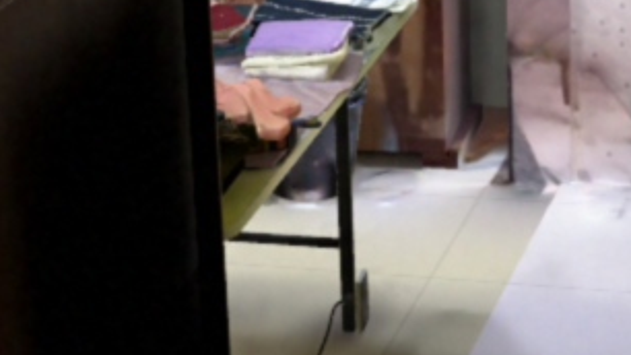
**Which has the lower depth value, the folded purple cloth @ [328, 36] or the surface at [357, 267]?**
The nearer one is the folded purple cloth @ [328, 36].

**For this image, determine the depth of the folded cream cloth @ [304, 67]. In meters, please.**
I'd say 4.87 m.

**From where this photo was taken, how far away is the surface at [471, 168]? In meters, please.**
6.51 m.

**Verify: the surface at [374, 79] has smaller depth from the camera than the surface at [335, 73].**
no

